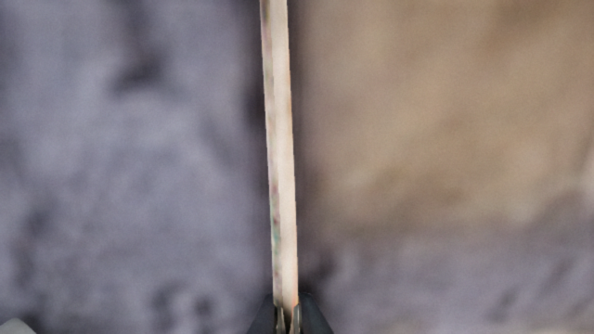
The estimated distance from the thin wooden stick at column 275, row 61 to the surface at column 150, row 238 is 5.0cm.
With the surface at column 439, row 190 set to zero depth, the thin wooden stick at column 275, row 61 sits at -2.2cm.
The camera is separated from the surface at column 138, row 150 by 7.2cm.
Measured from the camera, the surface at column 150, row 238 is 8.0cm away.
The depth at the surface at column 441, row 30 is 6.7cm.
